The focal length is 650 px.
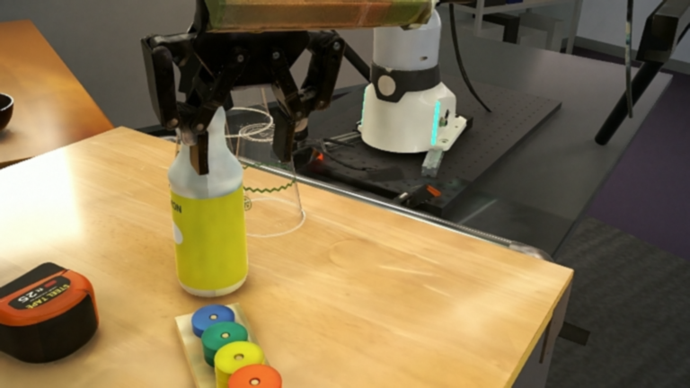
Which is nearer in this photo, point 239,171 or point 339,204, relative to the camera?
point 239,171

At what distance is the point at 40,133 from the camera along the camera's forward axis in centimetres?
136.2

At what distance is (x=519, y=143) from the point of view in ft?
4.070

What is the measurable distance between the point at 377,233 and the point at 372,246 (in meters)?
0.029

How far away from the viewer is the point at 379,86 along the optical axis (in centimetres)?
108.4

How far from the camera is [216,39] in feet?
1.383

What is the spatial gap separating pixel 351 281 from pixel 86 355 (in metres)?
0.255

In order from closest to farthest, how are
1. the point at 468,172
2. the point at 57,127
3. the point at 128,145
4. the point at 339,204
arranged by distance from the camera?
the point at 339,204, the point at 128,145, the point at 468,172, the point at 57,127

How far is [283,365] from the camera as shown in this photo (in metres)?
0.543

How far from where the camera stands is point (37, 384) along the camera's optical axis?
1.688 feet

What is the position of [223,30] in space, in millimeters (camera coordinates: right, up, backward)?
(-63, 85, -333)

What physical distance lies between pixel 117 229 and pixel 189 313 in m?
0.189

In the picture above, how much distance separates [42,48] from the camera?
197.0 centimetres

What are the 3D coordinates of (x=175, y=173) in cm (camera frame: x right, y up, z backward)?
(-15.0, 1.8, -57.3)

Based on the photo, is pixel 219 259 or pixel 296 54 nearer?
pixel 296 54

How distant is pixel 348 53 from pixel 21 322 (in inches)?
42.32

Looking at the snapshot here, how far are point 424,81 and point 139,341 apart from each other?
2.200 feet

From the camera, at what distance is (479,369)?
21.49 inches

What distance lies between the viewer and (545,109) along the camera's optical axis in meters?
1.386

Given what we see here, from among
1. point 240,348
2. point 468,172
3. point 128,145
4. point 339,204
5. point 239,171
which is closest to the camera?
point 240,348

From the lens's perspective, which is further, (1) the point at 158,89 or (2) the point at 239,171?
(2) the point at 239,171

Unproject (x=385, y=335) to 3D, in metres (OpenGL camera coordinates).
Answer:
(0.037, -0.128, -0.582)

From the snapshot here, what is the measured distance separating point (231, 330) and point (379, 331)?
0.449ft
